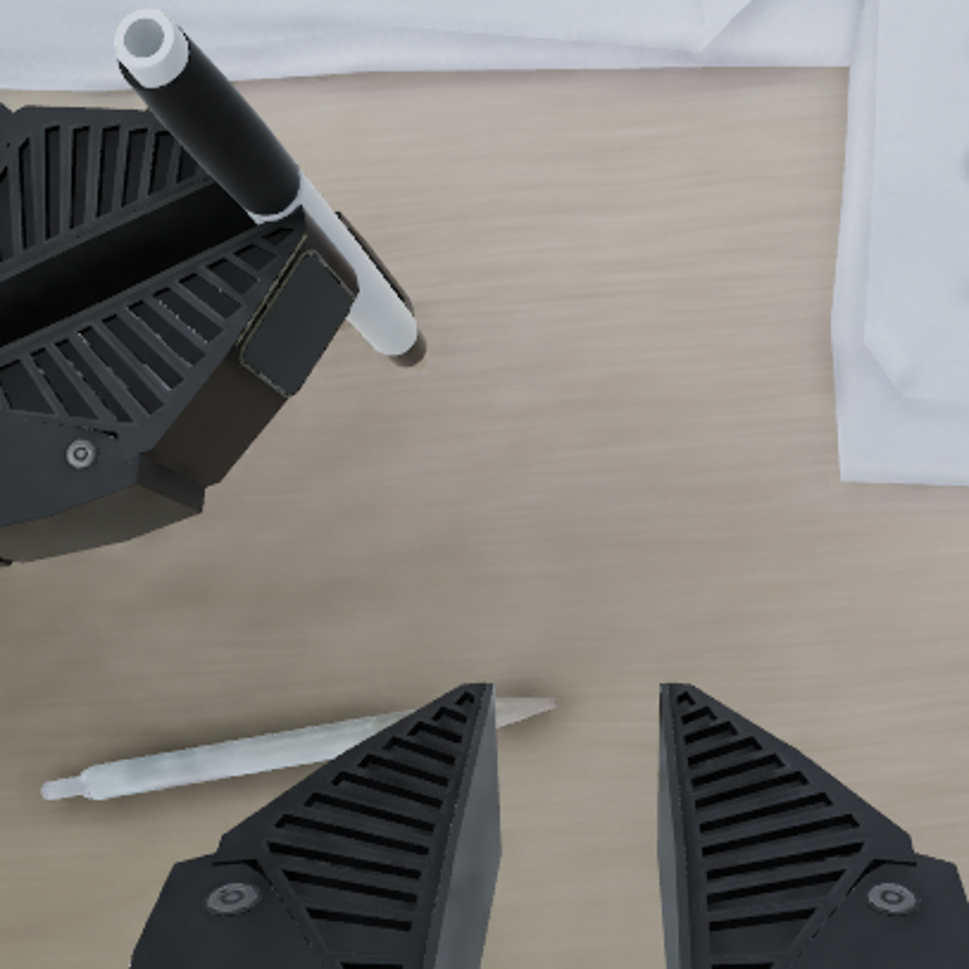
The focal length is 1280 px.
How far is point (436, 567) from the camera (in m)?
0.338
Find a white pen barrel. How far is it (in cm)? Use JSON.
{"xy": [377, 301], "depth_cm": 24.2}
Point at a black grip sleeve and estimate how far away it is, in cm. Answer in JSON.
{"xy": [189, 117], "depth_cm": 16.8}
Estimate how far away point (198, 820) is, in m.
0.337
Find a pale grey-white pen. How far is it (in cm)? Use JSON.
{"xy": [251, 763], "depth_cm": 32.9}
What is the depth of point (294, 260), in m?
0.200
